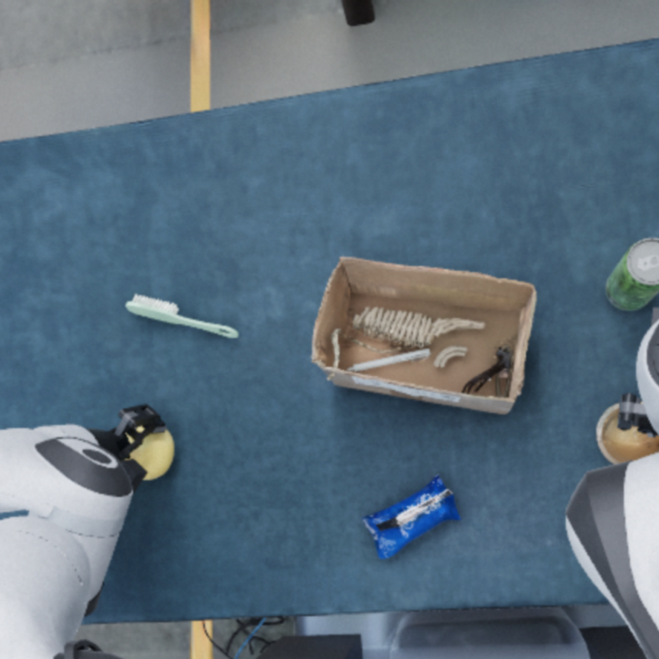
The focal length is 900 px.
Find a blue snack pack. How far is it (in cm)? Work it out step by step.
Position in the image: (393, 519)
Opposite edges: (373, 537), (452, 495)
Span in pixels = √((452 − 373)² + (537 − 495)²) = 89 px
True span ≈ 11.5 cm
Depth = focal length × true span ÷ span in pixels = 900 × 11.5 ÷ 89 = 116.3 cm
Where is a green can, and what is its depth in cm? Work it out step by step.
Position in the image: (639, 265)
Opposite edges: (623, 256), (658, 291)
Span in pixels = √((658 − 623)² + (291 − 256)²) = 49 px
True span ≈ 5.7 cm
Depth = focal length × true span ÷ span in pixels = 900 × 5.7 ÷ 49 = 104.7 cm
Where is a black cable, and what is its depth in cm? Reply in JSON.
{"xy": [503, 372], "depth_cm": 114.2}
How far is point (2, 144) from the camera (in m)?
1.369
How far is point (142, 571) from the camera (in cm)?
123.3
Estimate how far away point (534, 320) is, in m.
1.162
